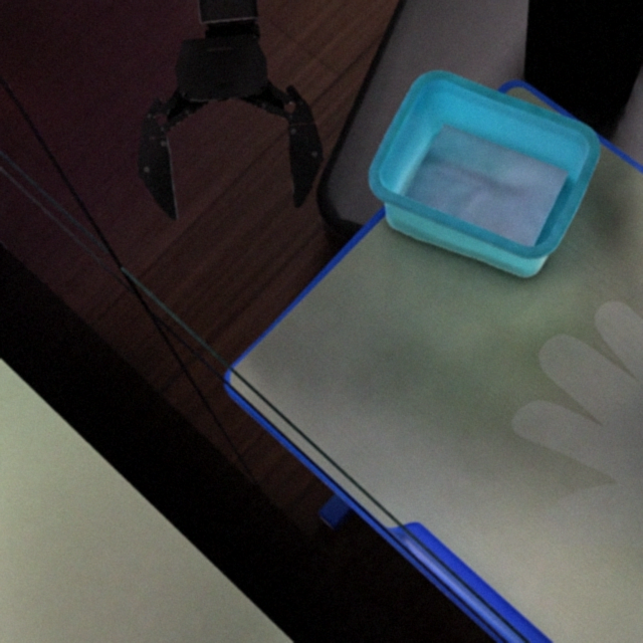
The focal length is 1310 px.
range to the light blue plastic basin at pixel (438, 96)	130 cm
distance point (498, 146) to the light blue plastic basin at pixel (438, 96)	8 cm
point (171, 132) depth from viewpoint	223 cm
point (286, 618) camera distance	193 cm
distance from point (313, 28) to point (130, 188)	42 cm
